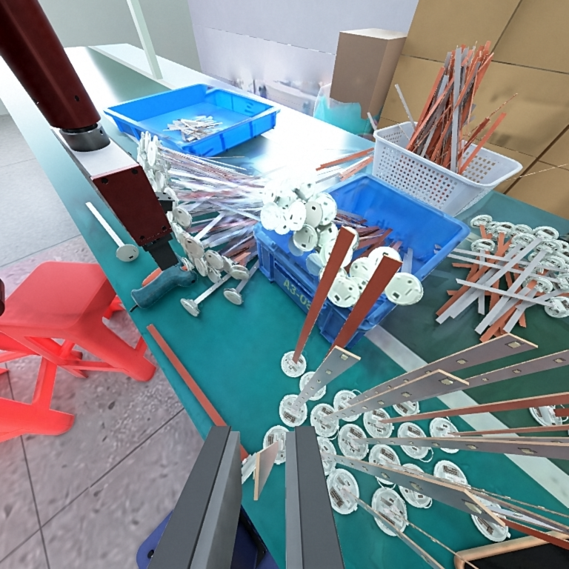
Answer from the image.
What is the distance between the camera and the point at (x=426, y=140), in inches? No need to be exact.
24 inches
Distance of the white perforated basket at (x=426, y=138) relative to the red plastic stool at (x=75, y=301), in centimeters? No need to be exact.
120 centimeters
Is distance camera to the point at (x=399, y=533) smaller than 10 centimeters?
no
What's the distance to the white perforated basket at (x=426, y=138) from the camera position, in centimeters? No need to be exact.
61 centimeters
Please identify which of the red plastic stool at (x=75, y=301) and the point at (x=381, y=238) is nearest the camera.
the point at (x=381, y=238)
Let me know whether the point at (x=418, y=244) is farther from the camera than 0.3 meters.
yes
